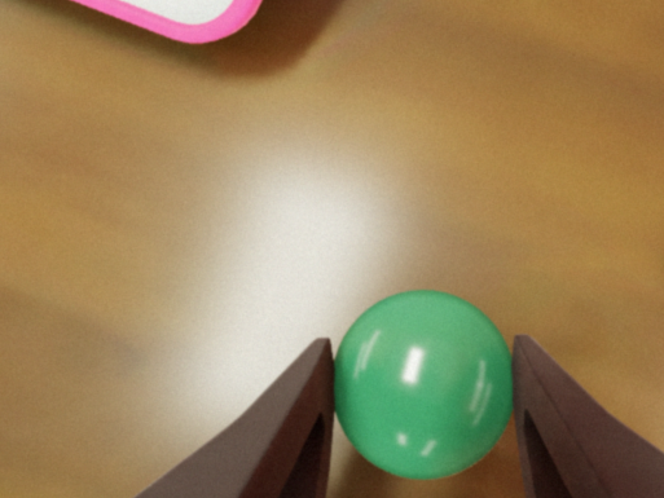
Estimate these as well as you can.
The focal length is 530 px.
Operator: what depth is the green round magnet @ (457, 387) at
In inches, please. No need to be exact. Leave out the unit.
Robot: 4
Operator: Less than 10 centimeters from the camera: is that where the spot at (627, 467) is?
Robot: Yes.
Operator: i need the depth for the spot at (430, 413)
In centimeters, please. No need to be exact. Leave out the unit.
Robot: 11
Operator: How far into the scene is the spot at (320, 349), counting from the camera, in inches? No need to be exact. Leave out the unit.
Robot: 4
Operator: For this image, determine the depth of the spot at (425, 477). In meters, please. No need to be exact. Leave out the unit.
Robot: 0.11
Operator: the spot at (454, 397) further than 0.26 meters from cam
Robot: No.
